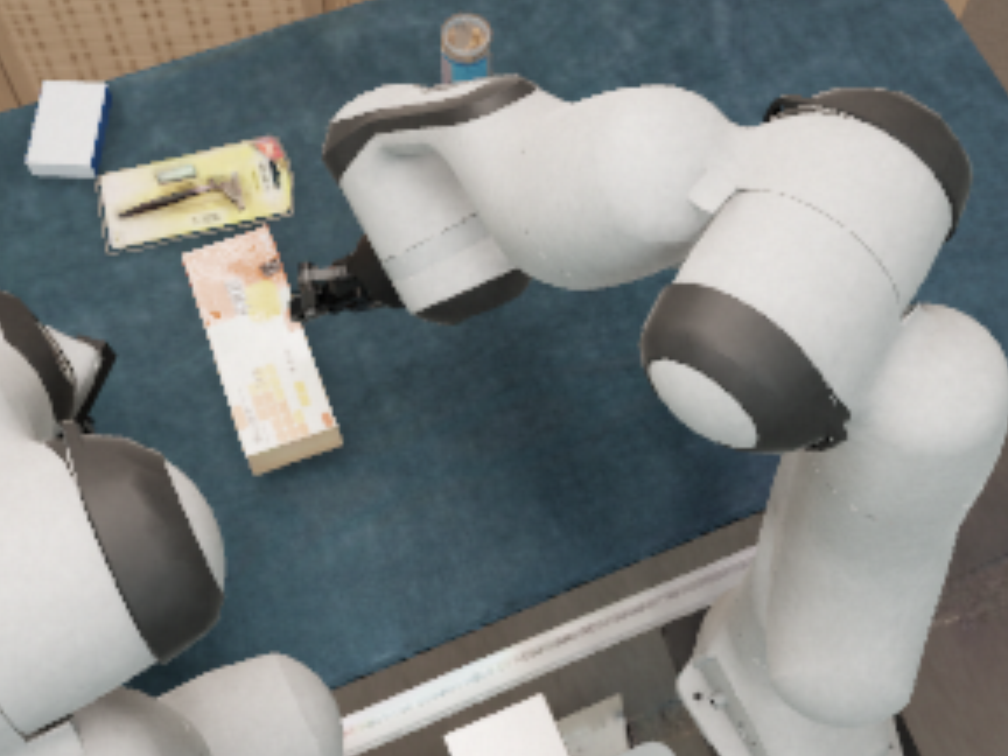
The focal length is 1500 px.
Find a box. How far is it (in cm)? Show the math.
Pixel: (302, 428)
Edges: (222, 242), (297, 457)
Apparent size = √((297 − 222)² + (457 − 242)²) = 228 px
True size ≈ 23.1 cm
Distance from the camera = focal length × true size / apparent size = 1500 × 23.1 / 228 = 152.0 cm
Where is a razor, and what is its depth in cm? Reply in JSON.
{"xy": [250, 180], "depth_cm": 156.4}
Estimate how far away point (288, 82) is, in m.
1.627
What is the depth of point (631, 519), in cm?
142.7
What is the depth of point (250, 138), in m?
1.592
